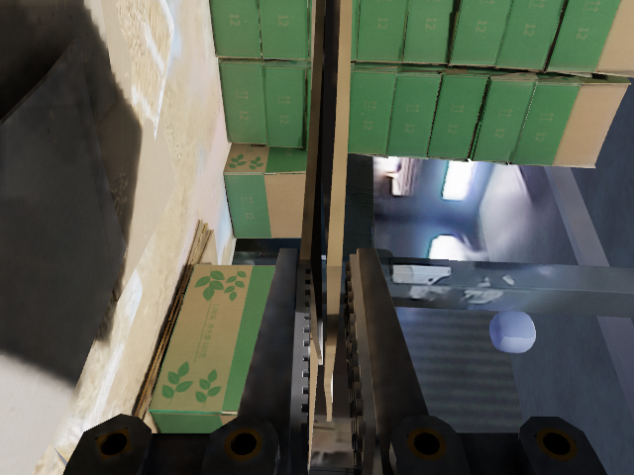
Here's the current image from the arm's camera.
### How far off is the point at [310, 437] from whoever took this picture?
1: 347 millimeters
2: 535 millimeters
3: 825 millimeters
3

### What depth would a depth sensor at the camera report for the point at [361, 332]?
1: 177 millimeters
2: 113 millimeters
2

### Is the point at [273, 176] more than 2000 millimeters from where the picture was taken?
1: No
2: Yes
1

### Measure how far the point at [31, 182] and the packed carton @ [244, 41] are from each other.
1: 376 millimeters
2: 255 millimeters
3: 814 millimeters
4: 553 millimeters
3

